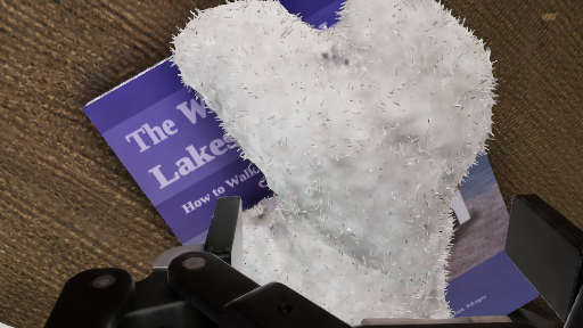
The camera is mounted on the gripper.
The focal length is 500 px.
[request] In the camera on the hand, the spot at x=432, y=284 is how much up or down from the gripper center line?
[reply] 42 mm down
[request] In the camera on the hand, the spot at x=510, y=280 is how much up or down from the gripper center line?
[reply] 91 mm down
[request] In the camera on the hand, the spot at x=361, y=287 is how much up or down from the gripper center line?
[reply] 39 mm down
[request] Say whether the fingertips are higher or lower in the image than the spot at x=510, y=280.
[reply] Higher
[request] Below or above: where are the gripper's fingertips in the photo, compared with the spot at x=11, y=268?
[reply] Above
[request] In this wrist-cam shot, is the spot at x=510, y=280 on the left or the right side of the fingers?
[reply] Right
